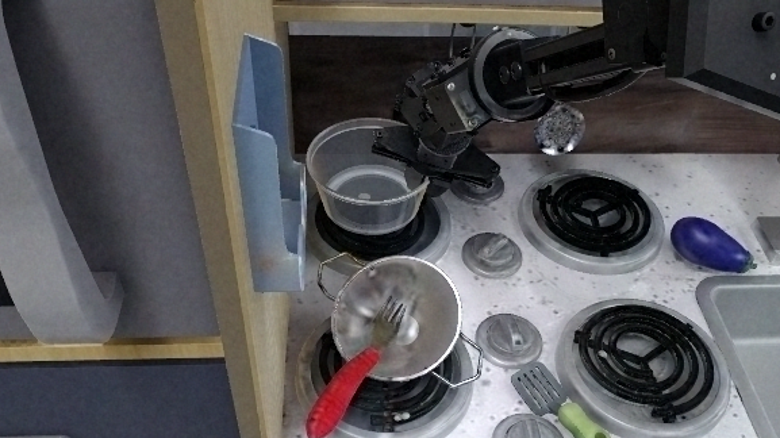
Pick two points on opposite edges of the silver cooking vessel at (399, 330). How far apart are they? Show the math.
Real span ≈ 9.7 cm
Edge pixels: (396, 382), (404, 255)
Apparent span = √((404 − 396)² + (382 − 255)²) = 127 px
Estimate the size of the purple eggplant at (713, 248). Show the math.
Real span ≈ 8.1 cm
Edge pixels: (672, 227), (754, 269)
Apparent span = √((754 − 672)² + (269 − 227)²) = 92 px
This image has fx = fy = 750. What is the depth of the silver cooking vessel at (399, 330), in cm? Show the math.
Distance from the camera = focal length × real span / apparent span = 750 × 9.7 / 127 = 57.3 cm
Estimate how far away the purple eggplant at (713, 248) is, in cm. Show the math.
Distance from the camera = focal length × real span / apparent span = 750 × 8.1 / 92 = 66.0 cm
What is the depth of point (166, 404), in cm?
41.4
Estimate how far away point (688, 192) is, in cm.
74.3
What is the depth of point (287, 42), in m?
0.65
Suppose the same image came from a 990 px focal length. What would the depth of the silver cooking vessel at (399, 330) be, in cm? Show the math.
Distance from the camera = focal length × real span / apparent span = 990 × 9.7 / 127 = 75.6 cm
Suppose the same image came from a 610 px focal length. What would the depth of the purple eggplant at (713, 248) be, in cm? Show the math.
Distance from the camera = focal length × real span / apparent span = 610 × 8.1 / 92 = 53.7 cm
